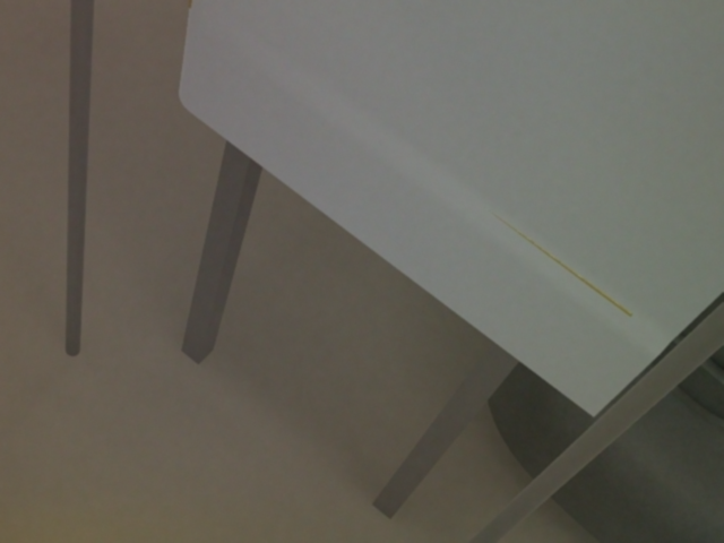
Prompt: Compute the depth of point 628,539 in camera coordinates. In m, please.
Response: ~1.46 m

Prompt: What's the distance from my viewpoint to point 520,393? In m, please.
Response: ~1.48 m

Prompt: Now find how far point 596,500 is from point 639,442. In m, please.
Response: ~0.12 m

Prompt: If I'm looking through this camera, how far away is point 596,500? In m, please.
Response: ~1.45 m

Prompt: Checking: how far is point 628,539 from point 520,393? In m, please.
Response: ~0.26 m

Prompt: From the camera, how far is point 639,442? In m, please.
Response: ~1.39 m

Prompt: Could you estimate how far point 679,519 is from the camera? In m, please.
Response: ~1.38 m

Prompt: What is the distance between the camera and point 617,476? In m, please.
Response: ~1.40 m

